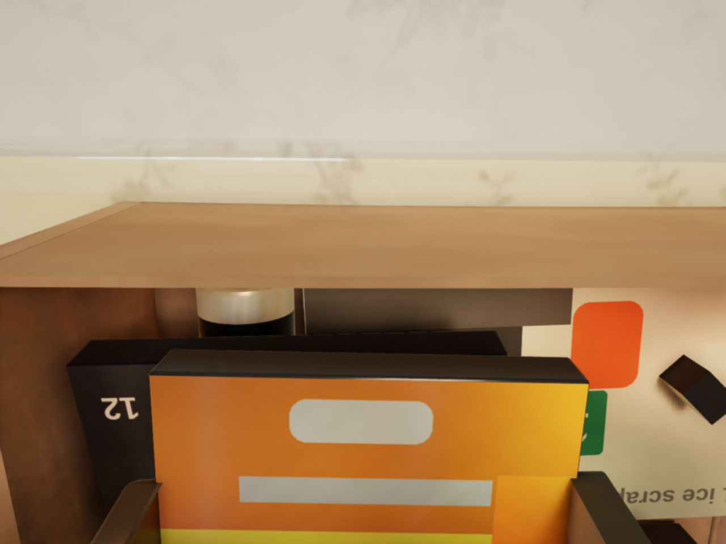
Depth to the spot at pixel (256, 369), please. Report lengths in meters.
I'd estimate 0.091 meters.

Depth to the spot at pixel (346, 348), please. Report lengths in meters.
I'd estimate 0.140 meters.

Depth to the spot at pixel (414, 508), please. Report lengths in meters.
I'd estimate 0.094 meters.

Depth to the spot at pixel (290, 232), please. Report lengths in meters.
I'd estimate 0.153 meters.

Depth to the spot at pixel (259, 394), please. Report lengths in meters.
I'd estimate 0.089 meters.

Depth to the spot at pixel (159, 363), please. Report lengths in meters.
I'd estimate 0.092 meters.

